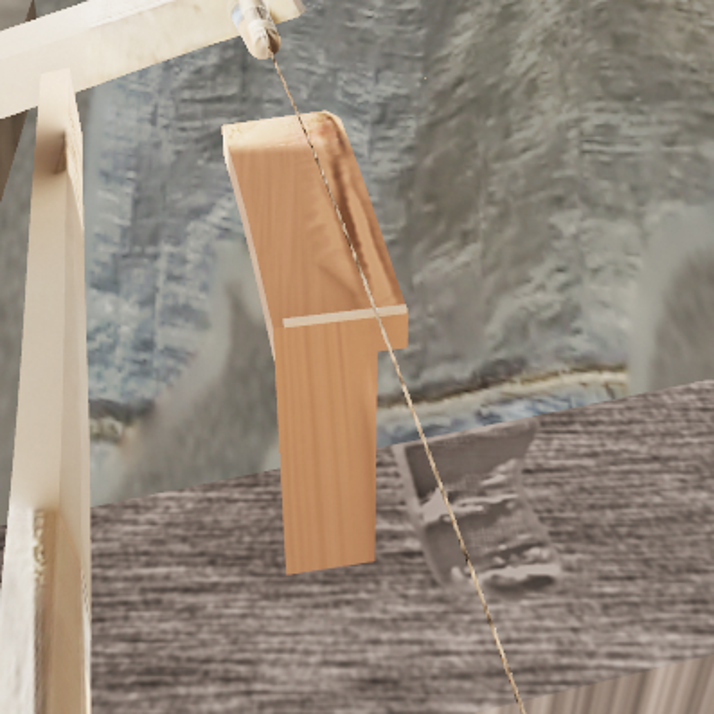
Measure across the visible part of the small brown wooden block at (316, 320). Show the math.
True size ~ 21.0 cm
Opposite edges: (286, 117), (352, 564)
Size in pixels = sqrt((352 - 286)**2 + (564 - 117)**2) = 452 px
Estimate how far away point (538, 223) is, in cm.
128.9
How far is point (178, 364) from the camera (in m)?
1.416
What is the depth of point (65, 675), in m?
0.342
